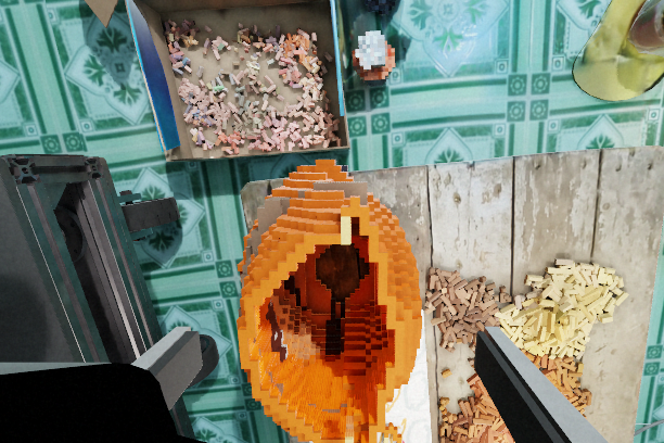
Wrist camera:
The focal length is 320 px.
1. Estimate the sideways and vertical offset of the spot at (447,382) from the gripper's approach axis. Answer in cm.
12.7 centimetres to the right, then 23.9 centimetres down
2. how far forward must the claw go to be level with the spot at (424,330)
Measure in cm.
roughly 29.7 centimetres
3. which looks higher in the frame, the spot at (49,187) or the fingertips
the spot at (49,187)
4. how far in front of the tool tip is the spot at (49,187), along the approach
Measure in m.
roughly 0.273 metres
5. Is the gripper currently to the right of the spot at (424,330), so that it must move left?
no
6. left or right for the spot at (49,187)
left
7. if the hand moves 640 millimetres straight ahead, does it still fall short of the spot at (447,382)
no
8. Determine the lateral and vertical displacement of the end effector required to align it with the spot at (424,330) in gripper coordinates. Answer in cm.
9.2 centimetres to the right, then 16.1 centimetres down
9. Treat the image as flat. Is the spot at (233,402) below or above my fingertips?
below
